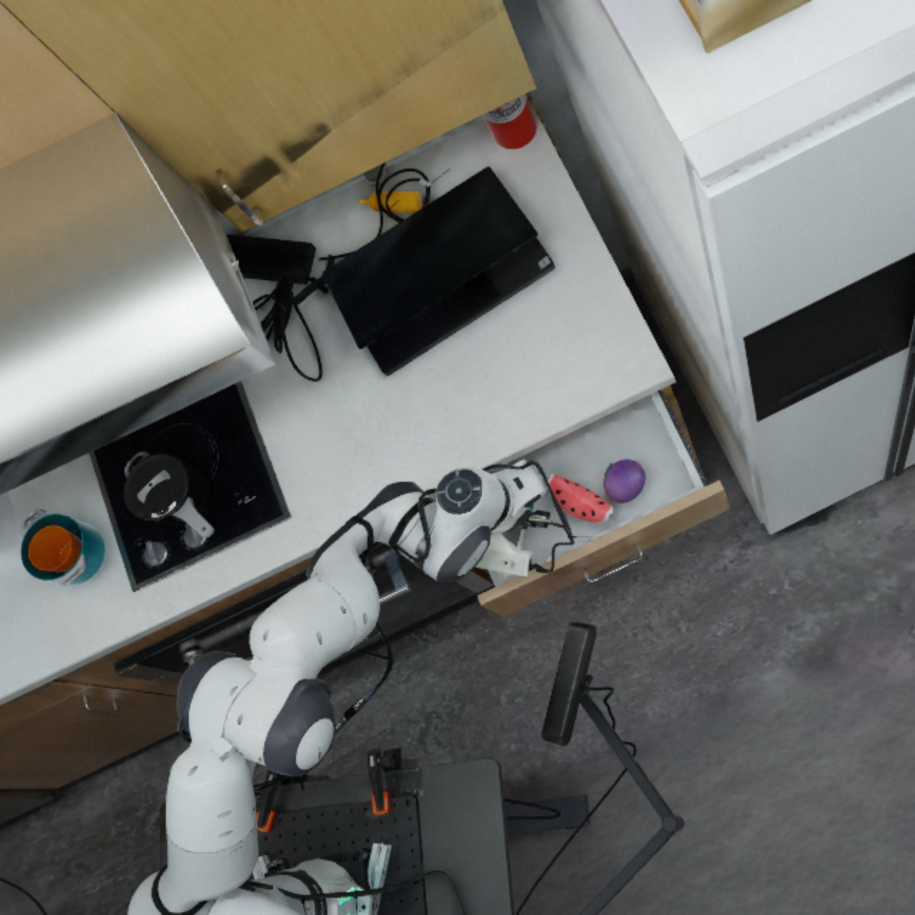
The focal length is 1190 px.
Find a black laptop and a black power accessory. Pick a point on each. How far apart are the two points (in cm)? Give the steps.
Black laptop: at (395, 280), depth ≈ 203.6 cm
Black power accessory: at (263, 253), depth ≈ 214.0 cm
Gap in the image plane ≈ 26.5 cm
Depth gap = 214.0 − 203.6 = 10.4 cm
Distance = √(gap in the image plane² + depth gap²) = √(26.5² + 10.4²) = 28.5 cm
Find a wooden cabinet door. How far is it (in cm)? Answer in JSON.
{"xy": [62, 732], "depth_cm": 239.9}
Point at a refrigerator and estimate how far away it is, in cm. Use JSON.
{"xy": [838, 282], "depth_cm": 151.0}
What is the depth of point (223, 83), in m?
1.349
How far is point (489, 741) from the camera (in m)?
2.759
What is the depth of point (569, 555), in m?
1.979
